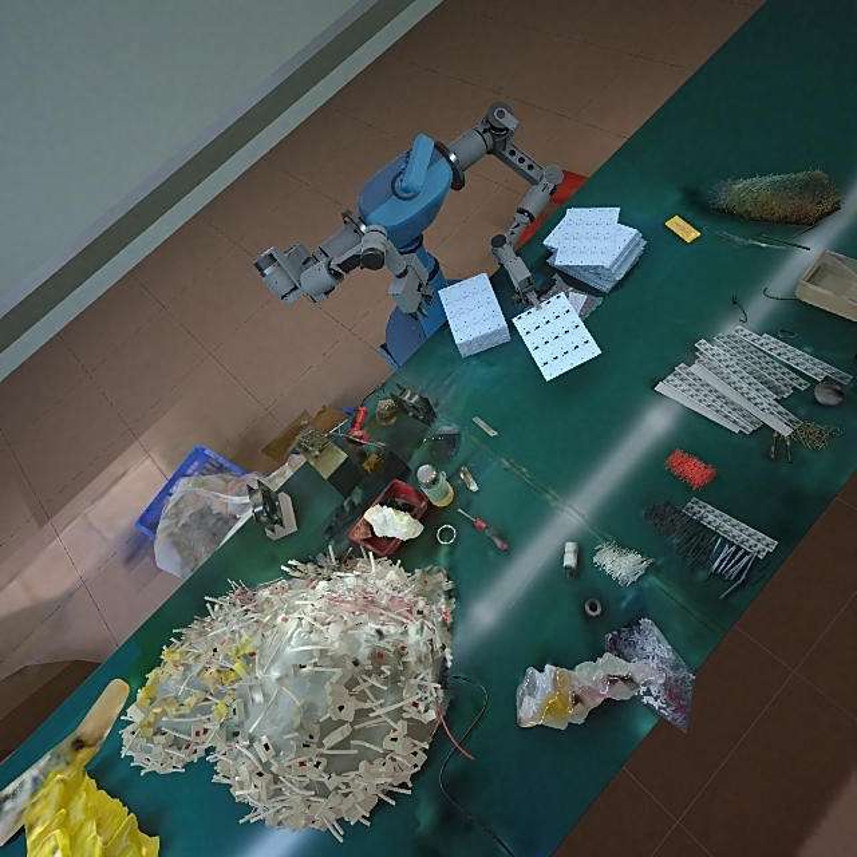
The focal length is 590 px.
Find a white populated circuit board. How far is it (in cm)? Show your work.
Pixel: (561, 336)
Endpoints: (530, 350), (582, 321)
Span in pixels = √((582 − 530)² + (350 − 321)²) = 60 px
True span ≈ 16.7 cm
Distance = focal length × true span / span in pixels = 590 × 16.7 / 60 = 164.2 cm
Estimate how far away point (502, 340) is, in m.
1.897
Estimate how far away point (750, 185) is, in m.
1.834
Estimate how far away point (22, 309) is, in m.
0.663
